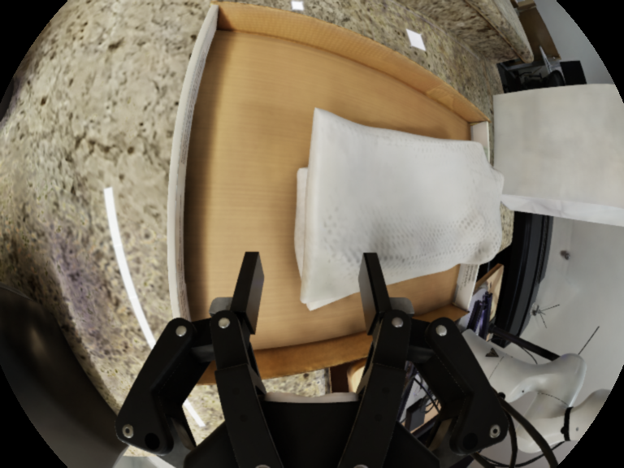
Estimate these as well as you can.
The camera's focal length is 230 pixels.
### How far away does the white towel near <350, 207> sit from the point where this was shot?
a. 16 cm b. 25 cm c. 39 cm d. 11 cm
a

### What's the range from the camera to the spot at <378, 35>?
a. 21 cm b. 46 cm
a

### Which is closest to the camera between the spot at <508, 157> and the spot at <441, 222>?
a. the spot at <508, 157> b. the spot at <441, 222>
b

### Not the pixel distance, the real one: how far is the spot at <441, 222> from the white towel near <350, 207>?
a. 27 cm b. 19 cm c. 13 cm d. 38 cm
c

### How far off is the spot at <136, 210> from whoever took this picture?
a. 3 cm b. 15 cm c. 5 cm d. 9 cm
b

